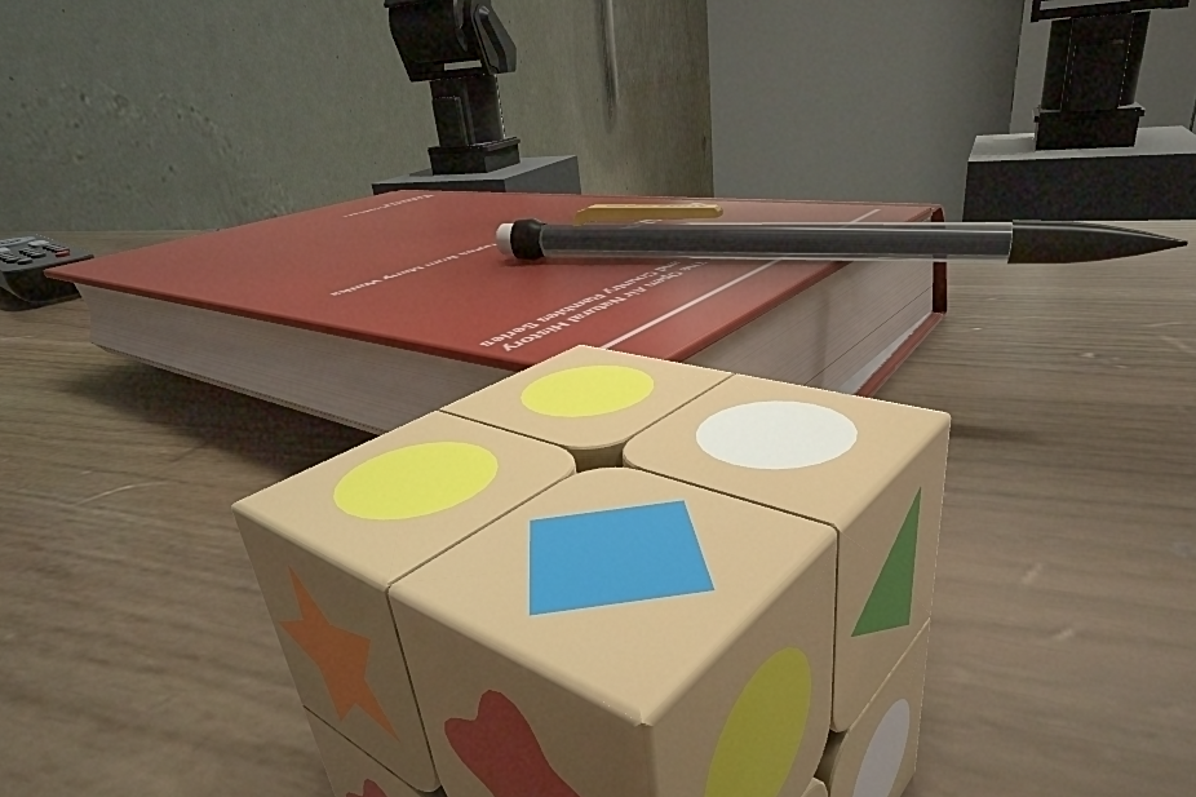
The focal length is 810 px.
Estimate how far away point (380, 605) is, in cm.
6.2
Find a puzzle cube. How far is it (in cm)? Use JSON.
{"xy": [636, 714], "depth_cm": 4.6}
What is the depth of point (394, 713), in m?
0.07
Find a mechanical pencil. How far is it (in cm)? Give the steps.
Pixel: (858, 237)
Endpoints: (495, 231), (1170, 237)
Size in the image = √((1170 - 495)² + (237 - 231)²) = 675 px
Physical size ≈ 14.6 cm
Depth = focal length × physical size / size in the image = 810 × 14.6 / 675 = 17.5 cm
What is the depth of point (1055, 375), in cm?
20.6
